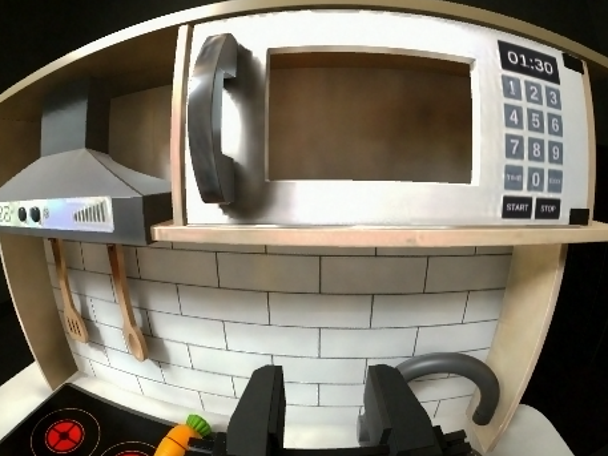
[request] i need the depth for the wooden spoon at 135,333
A) 14 centimetres
B) 26 centimetres
[reply] B) 26 centimetres
[request] how far the wooden spoon at 135,333 from the wooden slotted spatula at 76,329
A) 8 centimetres
B) 19 centimetres
C) 5 centimetres
D) 12 centimetres
[reply] D) 12 centimetres
[request] Which sits closer to the camera, the microwave door at 394,134 or the tap spout at 488,383, in this frame?
A) the tap spout
B) the microwave door
[reply] B) the microwave door
